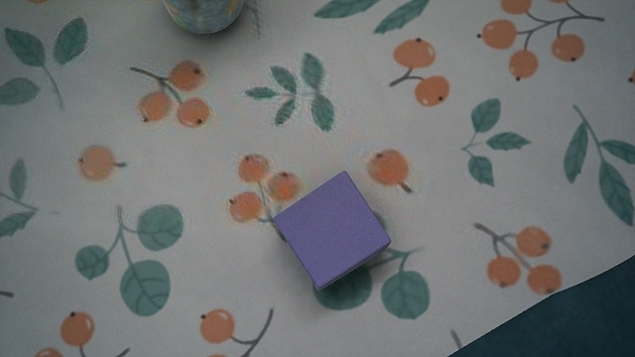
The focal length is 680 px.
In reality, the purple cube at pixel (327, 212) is 52 mm wide.
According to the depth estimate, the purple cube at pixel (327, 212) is 408 mm from the camera.
